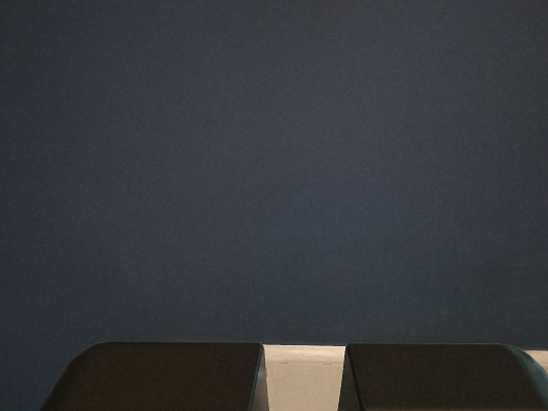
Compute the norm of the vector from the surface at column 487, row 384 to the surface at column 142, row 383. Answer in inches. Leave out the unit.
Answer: 1.3
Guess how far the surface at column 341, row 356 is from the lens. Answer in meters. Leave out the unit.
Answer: 0.167
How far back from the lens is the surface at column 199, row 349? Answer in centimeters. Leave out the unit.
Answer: 4.9
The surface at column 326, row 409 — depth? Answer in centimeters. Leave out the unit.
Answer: 16.3
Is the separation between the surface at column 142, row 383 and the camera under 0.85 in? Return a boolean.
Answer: False
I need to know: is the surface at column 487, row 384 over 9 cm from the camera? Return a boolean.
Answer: False
